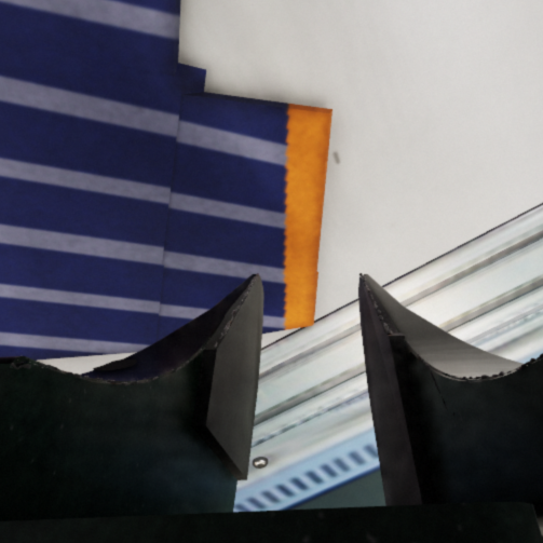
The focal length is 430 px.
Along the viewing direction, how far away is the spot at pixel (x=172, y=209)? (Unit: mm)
166 millimetres

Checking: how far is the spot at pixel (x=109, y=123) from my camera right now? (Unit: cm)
14.8 centimetres

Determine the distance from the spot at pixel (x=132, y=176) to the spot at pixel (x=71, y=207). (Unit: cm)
2.6 centimetres

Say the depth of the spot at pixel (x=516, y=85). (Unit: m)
0.150 metres

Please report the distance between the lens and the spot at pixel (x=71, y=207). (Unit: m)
0.164 metres

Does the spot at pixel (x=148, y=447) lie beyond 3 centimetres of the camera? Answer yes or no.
Yes

